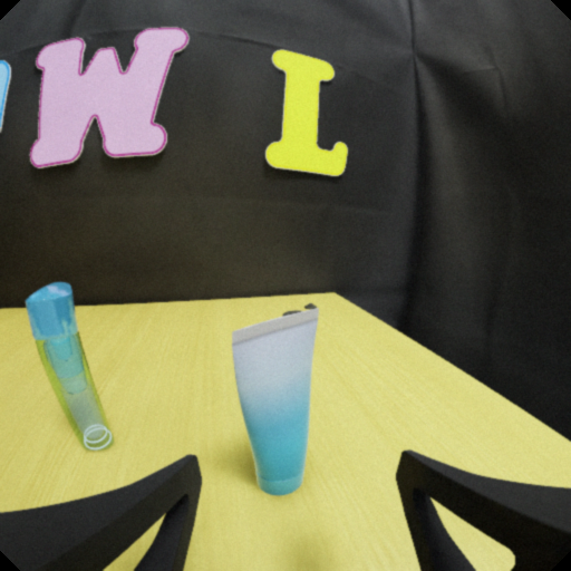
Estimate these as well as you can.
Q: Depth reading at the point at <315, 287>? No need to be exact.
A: 67 cm.
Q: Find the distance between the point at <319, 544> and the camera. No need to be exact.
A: 11 cm.
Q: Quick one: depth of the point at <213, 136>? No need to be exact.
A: 46 cm.
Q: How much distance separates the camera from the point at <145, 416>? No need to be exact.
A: 22 cm.
